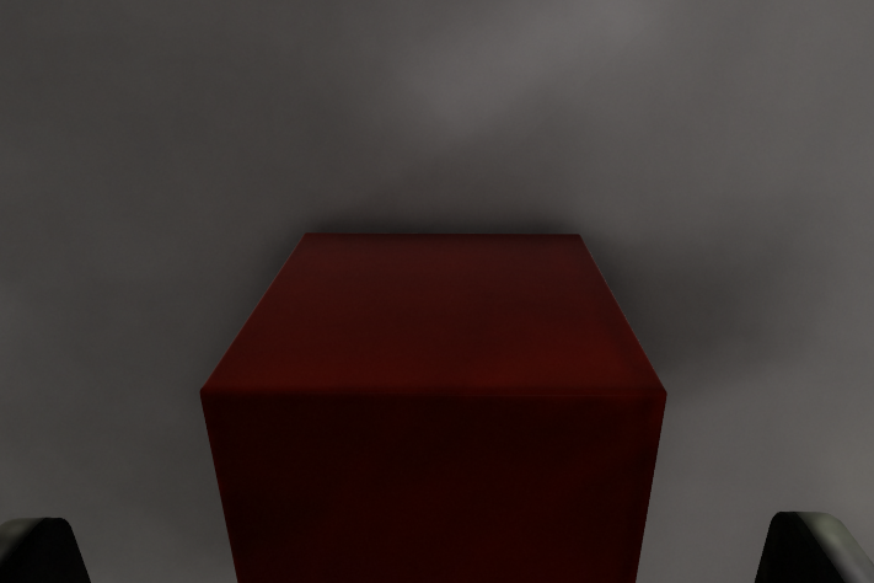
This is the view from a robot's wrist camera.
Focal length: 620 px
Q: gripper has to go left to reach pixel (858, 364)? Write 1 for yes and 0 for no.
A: 0
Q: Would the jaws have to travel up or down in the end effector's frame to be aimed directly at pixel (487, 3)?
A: Go up.
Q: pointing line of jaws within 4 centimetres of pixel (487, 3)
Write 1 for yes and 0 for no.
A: 0
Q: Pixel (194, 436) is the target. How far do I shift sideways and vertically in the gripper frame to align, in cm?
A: Shift 5.2 centimetres to the left and 2.5 centimetres down.
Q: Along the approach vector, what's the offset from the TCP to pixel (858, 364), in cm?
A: That'd be 4.5 centimetres.
